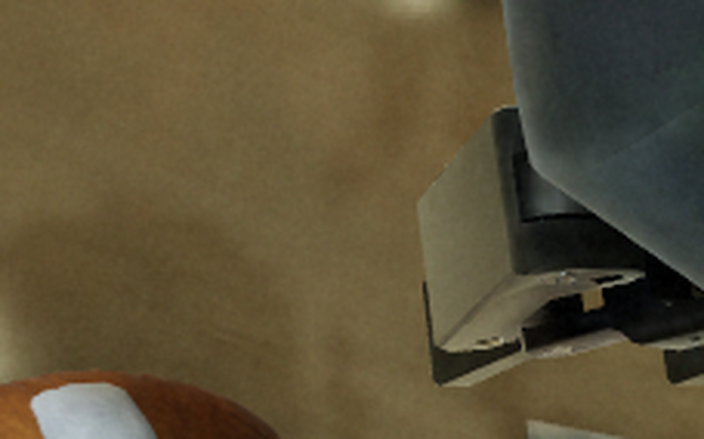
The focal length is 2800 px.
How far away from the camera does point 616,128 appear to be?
225mm

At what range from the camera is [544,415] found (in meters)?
0.614

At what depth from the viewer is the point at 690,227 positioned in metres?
0.232

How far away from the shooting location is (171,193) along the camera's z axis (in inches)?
23.22

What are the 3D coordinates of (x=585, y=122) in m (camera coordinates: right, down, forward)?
(0.019, -0.008, 0.230)

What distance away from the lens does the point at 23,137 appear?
22.73 inches

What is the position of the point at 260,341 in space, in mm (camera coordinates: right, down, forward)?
(-19, 26, 586)

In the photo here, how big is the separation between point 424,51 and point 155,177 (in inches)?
3.20

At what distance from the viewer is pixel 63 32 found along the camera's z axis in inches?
23.33

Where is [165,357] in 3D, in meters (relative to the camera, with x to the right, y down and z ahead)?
(-0.038, 0.028, 0.573)

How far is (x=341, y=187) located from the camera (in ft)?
2.007

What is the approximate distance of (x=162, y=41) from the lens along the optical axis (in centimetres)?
60.4

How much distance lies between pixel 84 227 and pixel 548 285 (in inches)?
6.41

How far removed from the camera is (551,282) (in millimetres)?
432
